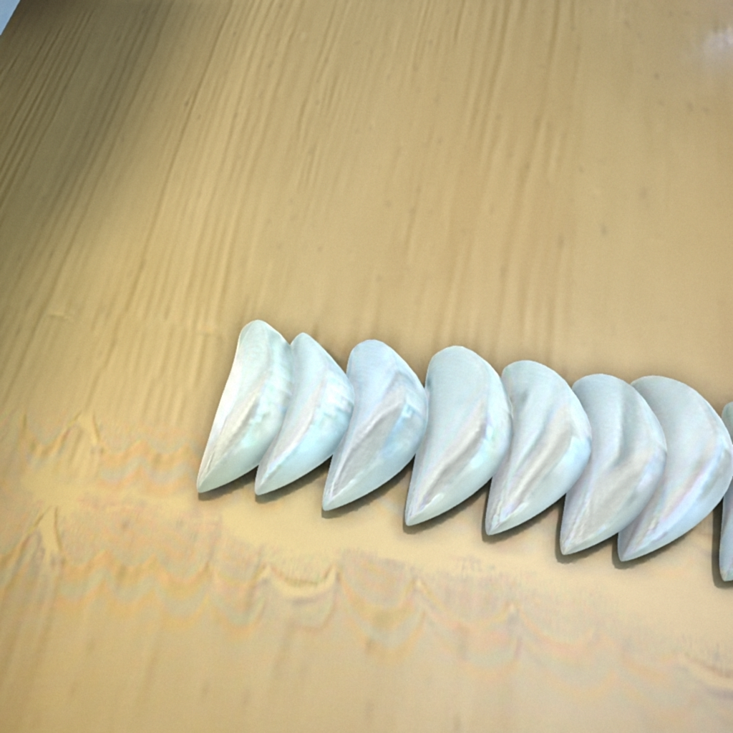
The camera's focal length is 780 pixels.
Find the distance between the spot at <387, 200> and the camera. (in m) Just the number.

0.240

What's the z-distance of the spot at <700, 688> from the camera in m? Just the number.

0.169

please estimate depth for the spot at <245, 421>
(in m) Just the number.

0.187

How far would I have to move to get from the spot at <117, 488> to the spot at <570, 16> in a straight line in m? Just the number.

0.216

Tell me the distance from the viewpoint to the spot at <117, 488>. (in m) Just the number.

0.204

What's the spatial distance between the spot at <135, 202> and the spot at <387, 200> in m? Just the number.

0.081

